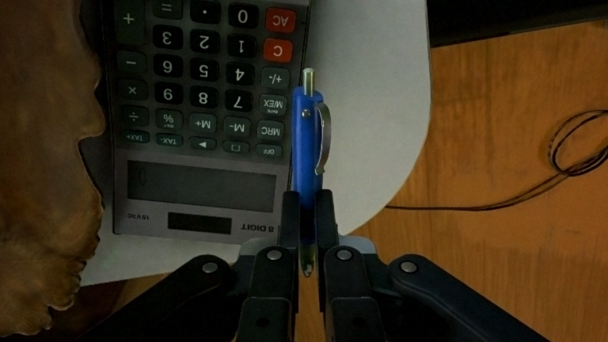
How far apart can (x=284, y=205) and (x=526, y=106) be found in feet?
3.318

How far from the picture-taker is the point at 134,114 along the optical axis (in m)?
0.244

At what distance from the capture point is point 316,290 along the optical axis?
1309 millimetres

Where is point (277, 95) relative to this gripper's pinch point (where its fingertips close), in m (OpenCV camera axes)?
(-0.015, -0.054, 0.054)

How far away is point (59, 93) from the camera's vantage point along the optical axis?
0.729ft

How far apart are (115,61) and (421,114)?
161 millimetres

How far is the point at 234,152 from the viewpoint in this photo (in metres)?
0.254

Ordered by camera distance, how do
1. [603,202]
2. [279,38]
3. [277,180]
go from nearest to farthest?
[279,38] < [277,180] < [603,202]

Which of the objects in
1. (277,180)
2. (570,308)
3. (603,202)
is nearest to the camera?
(277,180)

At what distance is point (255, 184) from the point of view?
0.264 meters

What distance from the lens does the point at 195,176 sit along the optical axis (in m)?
0.262

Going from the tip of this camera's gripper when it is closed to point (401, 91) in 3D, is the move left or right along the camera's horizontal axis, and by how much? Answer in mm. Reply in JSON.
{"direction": "right", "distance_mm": 51}

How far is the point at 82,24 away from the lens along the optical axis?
0.638 ft

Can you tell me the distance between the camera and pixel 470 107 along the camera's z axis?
1.042 m

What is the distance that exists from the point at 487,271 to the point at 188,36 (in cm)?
122.5

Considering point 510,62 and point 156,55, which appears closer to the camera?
point 156,55

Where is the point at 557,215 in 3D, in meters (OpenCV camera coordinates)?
(0.632, 0.111, 1.182)

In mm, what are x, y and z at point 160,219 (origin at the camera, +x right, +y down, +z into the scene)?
(-81, 27, 268)

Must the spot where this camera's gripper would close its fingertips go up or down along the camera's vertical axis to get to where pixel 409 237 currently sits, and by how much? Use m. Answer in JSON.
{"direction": "down", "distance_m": 0.156}

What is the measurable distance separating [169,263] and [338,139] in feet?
0.463

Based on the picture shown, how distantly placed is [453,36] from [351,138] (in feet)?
0.785

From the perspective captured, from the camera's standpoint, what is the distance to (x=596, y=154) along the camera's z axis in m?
1.089

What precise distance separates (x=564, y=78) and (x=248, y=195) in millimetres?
968

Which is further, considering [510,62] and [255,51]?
[510,62]

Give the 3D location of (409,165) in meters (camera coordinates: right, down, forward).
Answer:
(0.061, -0.003, 0.276)

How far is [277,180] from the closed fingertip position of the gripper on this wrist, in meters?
0.078

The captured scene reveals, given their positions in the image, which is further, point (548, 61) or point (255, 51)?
point (548, 61)
